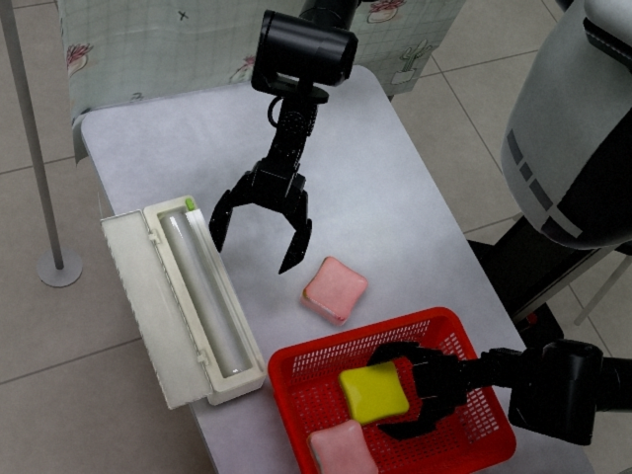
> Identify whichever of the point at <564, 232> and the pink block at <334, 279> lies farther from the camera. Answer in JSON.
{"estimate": "pink block at <334, 279>"}
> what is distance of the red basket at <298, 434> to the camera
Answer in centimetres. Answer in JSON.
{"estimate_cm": 104.9}
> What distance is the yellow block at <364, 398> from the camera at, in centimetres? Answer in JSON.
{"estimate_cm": 117.5}
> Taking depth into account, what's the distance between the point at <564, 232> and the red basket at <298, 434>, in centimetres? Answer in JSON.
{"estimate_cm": 47.9}
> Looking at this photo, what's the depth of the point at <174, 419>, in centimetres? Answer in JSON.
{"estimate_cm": 185.3}
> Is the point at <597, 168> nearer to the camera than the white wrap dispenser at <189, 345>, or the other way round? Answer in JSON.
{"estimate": "point at <597, 168>"}
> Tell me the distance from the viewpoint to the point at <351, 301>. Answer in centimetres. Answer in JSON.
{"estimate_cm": 124.4}
